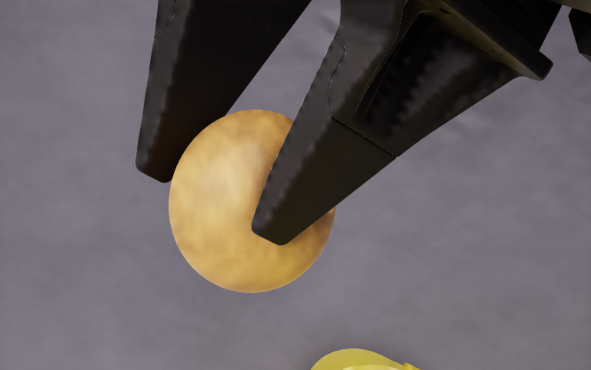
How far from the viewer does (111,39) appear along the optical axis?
1.887ft

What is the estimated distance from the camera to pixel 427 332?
0.477 meters

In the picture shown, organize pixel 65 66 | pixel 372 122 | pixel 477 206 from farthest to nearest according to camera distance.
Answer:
pixel 65 66 → pixel 477 206 → pixel 372 122

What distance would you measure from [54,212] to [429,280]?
12.8 cm

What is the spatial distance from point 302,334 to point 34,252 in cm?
9.4

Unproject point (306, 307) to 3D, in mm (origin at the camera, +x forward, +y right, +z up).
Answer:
(483, 4, -39)

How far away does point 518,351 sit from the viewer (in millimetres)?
472

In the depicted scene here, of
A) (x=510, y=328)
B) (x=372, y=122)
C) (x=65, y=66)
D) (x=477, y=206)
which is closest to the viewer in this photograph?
(x=372, y=122)

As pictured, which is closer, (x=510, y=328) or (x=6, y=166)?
(x=510, y=328)

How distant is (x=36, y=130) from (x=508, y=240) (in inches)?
6.70

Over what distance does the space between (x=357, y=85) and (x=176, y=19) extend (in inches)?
2.61

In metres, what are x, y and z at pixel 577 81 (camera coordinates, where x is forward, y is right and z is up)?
(0.565, 0.105, 0.039)

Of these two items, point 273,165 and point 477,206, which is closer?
point 273,165

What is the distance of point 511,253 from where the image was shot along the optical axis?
502mm

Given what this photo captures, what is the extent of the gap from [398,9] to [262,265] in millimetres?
79

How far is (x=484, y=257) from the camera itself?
0.500 meters

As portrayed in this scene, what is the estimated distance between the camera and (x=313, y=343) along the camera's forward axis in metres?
0.472

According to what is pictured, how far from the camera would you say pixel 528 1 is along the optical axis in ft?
1.146

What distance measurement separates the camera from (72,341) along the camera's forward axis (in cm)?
47.0

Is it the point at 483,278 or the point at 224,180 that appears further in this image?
the point at 483,278

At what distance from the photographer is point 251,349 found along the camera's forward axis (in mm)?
470

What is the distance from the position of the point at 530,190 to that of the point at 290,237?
0.572 ft

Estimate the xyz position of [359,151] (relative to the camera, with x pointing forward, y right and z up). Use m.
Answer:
(0.365, 0.015, 0.008)
